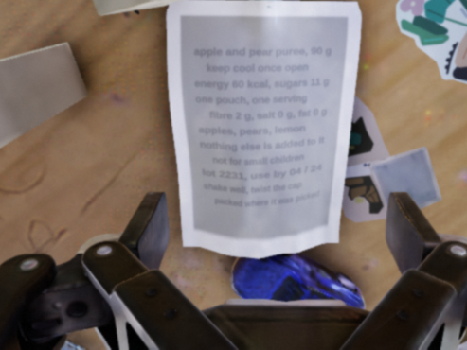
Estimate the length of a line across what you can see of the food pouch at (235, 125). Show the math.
Actual size ≈ 7.8 cm
Edges: (172, 125), (351, 125)
Size in pixels = 351 - 172 = 179 px
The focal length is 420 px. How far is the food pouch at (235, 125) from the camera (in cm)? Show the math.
Distance = focal length * actual size / size in pixels = 420 * 7.8 / 179 = 18.3 cm
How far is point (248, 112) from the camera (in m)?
0.176
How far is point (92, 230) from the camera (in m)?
0.221
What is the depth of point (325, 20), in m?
0.175
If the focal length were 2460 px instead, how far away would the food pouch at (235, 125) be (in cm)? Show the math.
Distance = focal length * actual size / size in pixels = 2460 * 7.8 / 179 = 107.2 cm
